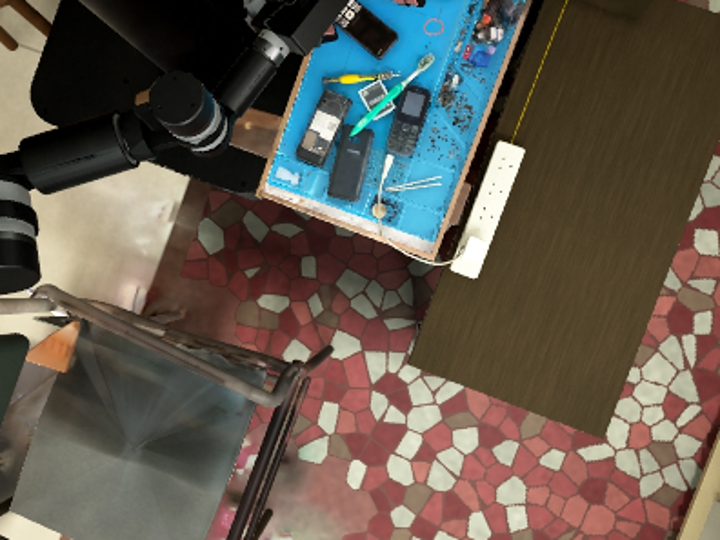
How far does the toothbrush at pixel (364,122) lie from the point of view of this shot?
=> 109.5 cm
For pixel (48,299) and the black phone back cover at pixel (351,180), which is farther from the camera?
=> Pixel (48,299)
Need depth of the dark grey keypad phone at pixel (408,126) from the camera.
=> 108.7 cm
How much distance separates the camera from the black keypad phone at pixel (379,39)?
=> 109.8 cm
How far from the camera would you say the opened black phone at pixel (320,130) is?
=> 110.8 cm
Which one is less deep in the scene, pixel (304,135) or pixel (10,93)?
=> Pixel (304,135)
